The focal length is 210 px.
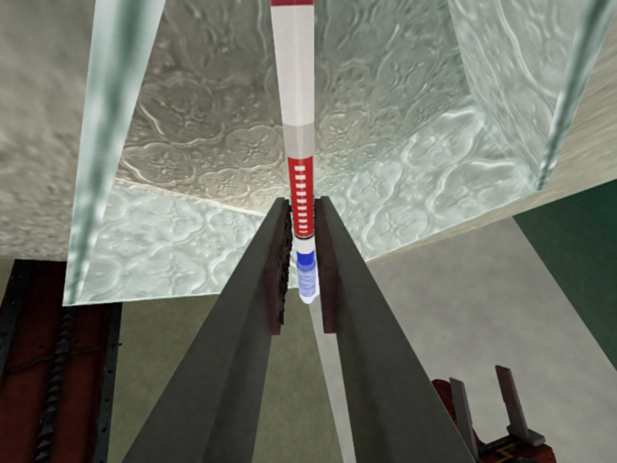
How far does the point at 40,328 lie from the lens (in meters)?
0.35

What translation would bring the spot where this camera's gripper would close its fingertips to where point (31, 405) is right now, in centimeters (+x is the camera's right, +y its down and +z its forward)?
(-40.2, 26.0, 21.7)

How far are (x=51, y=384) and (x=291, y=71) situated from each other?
20.79 inches

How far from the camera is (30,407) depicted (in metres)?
0.31

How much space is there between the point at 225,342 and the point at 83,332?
55.2 centimetres

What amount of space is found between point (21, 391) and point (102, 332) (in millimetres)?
103

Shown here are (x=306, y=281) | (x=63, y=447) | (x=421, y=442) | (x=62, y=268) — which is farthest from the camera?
(x=62, y=268)

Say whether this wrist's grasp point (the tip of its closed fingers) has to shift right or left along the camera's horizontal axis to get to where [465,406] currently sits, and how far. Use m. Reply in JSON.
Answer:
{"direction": "right", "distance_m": 0.232}

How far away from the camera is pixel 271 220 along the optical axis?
0.07 m

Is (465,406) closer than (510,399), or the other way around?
(465,406)

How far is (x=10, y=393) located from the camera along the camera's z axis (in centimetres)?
30.5

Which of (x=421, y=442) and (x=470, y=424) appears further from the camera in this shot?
(x=470, y=424)

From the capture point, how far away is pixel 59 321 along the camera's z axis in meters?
0.37

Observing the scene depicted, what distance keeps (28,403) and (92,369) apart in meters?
0.07

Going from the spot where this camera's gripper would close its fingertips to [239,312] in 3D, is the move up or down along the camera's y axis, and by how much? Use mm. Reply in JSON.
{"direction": "down", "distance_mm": 18}

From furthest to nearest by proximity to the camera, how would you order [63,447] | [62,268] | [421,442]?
[62,268] > [63,447] > [421,442]

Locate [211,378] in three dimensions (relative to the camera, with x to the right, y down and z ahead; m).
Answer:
(-0.011, 0.017, 0.024)

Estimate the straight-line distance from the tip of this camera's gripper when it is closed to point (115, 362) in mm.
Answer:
491

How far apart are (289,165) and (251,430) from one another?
68mm

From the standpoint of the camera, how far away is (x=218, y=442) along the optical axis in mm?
21

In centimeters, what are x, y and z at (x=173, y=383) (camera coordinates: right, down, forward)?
(-1.5, 1.7, 2.4)

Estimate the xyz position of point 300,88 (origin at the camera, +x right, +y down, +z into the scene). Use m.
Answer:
(-0.002, -0.038, 0.057)

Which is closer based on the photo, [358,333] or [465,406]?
[358,333]

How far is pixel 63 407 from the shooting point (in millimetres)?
335

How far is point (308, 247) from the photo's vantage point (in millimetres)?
104

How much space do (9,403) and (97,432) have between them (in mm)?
120

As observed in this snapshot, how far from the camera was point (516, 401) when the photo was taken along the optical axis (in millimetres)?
340
